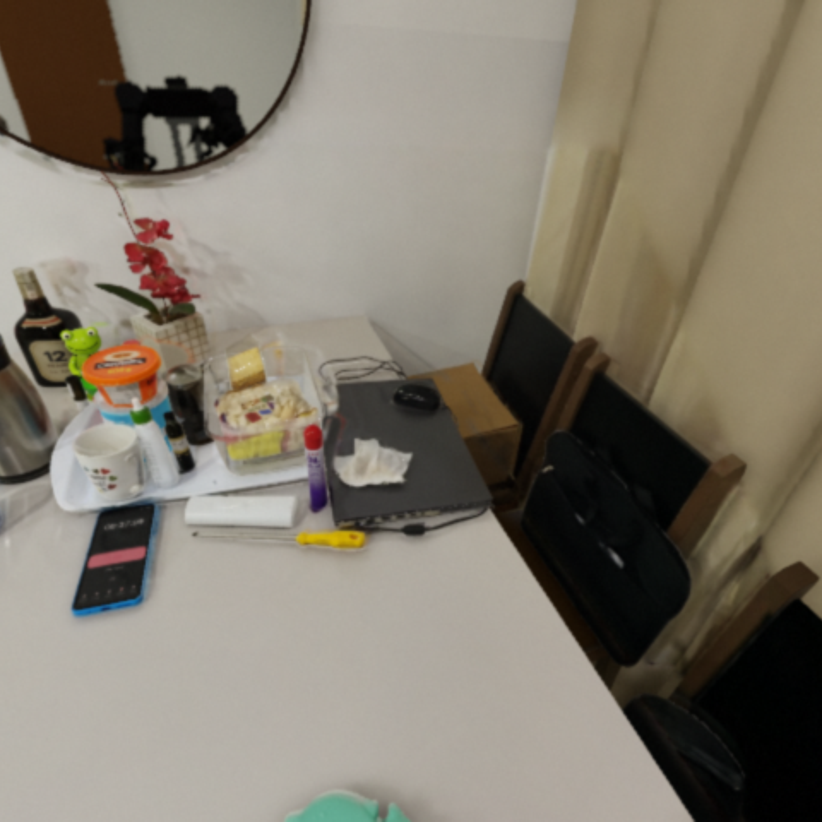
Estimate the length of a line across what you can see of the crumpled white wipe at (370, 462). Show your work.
Real span ~ 12.0 cm
Endpoints: (334, 462), (407, 462)
Apparent span = 407 - 334 = 73 px
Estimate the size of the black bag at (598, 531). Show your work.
Real span ~ 38.4 cm
Endpoints: (544, 453), (664, 626)
Apparent span = sqrt((664 - 544)**2 + (626 - 453)**2) = 211 px
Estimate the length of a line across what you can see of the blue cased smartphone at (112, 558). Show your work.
Real span ~ 8.9 cm
Endpoints: (85, 554), (148, 565)
Apparent span = sqrt((148 - 85)**2 + (565 - 554)**2) = 64 px
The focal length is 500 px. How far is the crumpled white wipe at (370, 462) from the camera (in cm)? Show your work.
Depth = focal length * real span / apparent span = 500 * 12.0 / 73 = 82.2 cm
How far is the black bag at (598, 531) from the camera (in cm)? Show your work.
Depth = focal length * real span / apparent span = 500 * 38.4 / 211 = 91.0 cm
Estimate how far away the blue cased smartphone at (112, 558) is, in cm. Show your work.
Depth = focal length * real span / apparent span = 500 * 8.9 / 64 = 69.5 cm
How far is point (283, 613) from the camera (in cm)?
63.4
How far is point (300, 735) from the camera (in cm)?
52.4
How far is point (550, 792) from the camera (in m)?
0.495
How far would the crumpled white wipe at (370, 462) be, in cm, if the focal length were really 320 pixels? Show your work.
Depth = focal length * real span / apparent span = 320 * 12.0 / 73 = 52.6 cm
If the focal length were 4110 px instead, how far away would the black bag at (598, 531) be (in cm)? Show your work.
Depth = focal length * real span / apparent span = 4110 * 38.4 / 211 = 748.0 cm
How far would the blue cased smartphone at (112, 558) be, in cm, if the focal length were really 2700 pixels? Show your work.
Depth = focal length * real span / apparent span = 2700 * 8.9 / 64 = 375.5 cm
